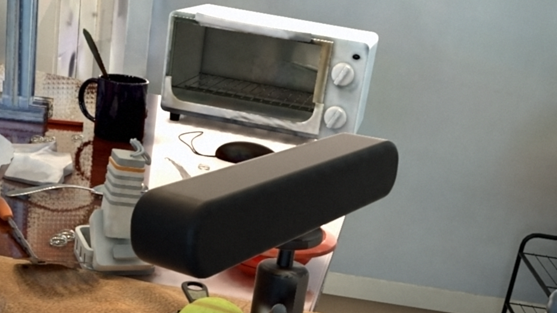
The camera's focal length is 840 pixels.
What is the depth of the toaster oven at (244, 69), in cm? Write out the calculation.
True size ≈ 36.9 cm
Opposite edges: (164, 59), (369, 85)
Size in pixels = sqrt((369 - 164)^2 + (85 - 59)^2) = 207 px
Depth = focal length * true size / size in pixels = 840 * 36.9 / 207 = 149.7 cm
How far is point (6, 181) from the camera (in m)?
1.095
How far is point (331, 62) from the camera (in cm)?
145.4
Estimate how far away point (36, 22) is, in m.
1.393
